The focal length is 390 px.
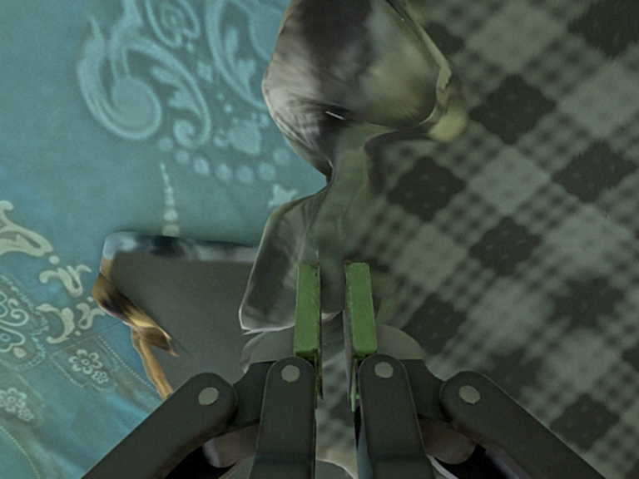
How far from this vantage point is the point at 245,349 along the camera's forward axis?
179mm

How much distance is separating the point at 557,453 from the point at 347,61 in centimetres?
13.1

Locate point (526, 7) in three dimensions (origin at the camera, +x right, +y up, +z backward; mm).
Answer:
(70, 79, -133)

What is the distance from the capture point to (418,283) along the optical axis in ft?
0.506

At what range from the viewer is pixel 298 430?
8.2 centimetres

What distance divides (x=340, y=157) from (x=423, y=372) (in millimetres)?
83

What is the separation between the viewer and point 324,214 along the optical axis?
0.141 m

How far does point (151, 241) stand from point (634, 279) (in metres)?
0.351

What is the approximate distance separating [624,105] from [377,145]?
0.292 feet

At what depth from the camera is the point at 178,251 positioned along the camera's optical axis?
36.5 centimetres

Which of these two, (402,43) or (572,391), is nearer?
(402,43)

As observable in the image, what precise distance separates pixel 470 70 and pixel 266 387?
0.411 ft

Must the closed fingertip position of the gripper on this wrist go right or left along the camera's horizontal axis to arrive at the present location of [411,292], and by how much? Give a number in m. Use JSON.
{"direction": "right", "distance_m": 0.032}

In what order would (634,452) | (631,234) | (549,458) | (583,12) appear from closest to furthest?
(549,458)
(583,12)
(631,234)
(634,452)

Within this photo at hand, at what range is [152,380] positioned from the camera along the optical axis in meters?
0.400

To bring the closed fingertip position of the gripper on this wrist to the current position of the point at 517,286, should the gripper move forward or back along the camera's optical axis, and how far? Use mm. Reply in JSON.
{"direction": "forward", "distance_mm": 27}

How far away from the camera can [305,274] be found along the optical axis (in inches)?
4.87

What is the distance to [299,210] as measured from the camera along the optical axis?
158mm

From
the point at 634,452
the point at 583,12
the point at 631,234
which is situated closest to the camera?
the point at 583,12

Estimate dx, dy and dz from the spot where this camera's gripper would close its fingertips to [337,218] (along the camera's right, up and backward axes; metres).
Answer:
(0.002, 0.024, -0.003)

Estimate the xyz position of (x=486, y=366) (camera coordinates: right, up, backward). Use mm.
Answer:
(72, -55, -167)

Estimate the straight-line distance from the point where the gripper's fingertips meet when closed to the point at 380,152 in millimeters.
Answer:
53

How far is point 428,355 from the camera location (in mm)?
164

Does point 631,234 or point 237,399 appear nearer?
point 237,399

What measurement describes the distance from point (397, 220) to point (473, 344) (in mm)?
66

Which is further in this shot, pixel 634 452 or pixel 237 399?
pixel 634 452

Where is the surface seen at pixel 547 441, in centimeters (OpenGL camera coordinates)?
(4.7, -4.1, -8.0)
